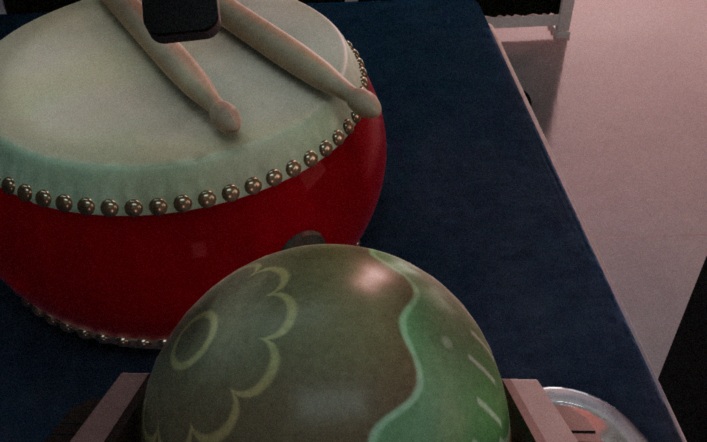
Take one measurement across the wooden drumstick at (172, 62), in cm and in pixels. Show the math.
Physical size ~ 1.6 cm
Endpoints: (163, 71), (186, 50)
Size in pixels = sqrt((186 - 163)**2 + (71 - 50)**2) = 31 px
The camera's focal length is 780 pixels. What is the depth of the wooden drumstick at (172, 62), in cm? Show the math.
Depth = focal length * physical size / size in pixels = 780 * 1.6 / 31 = 40.3 cm
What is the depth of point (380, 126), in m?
0.444
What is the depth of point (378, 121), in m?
0.442
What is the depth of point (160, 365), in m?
0.125
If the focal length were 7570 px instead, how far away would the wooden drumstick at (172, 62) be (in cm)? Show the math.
Depth = focal length * physical size / size in pixels = 7570 * 1.6 / 31 = 390.7 cm
